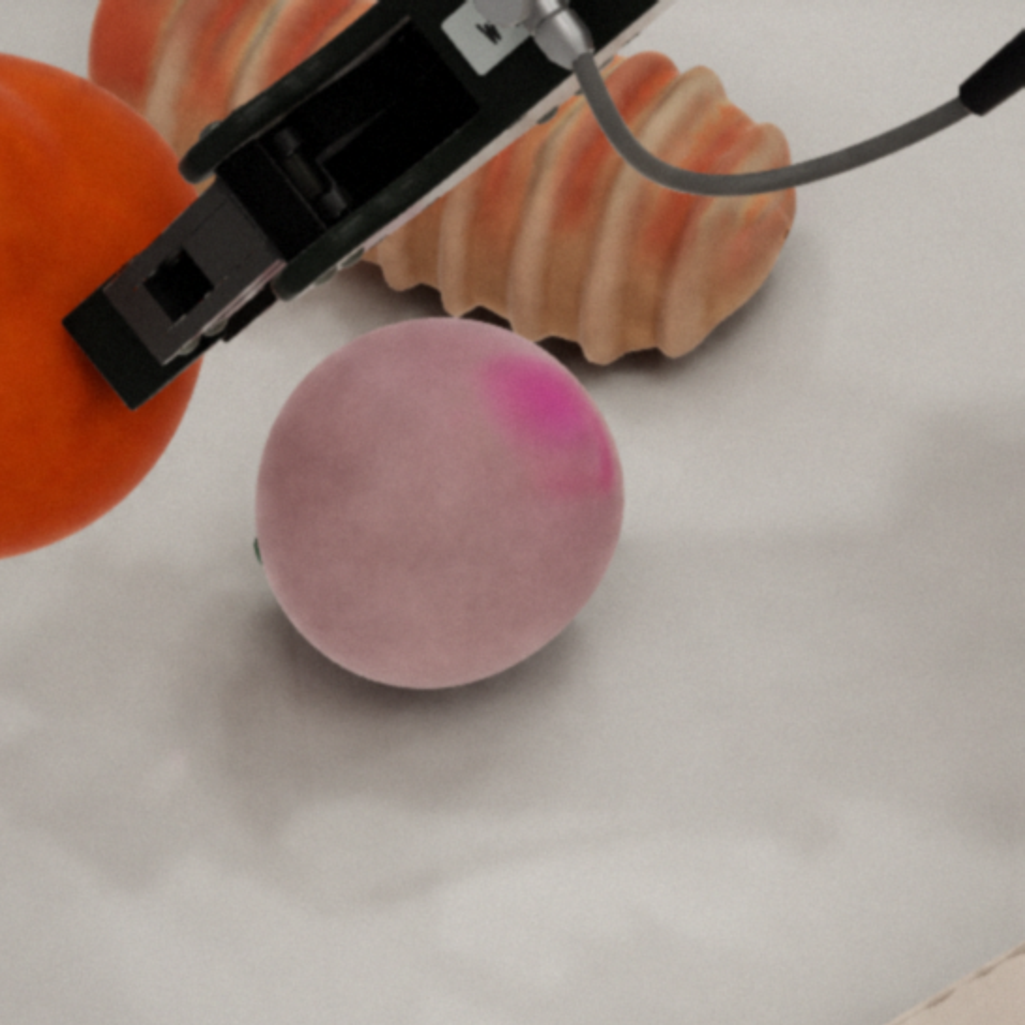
How wide should I open the fingers to get around the pink round toy in centimetres? Answer: 6.6
From the camera, how far is the pink round toy in centimetres? Answer: 78.0
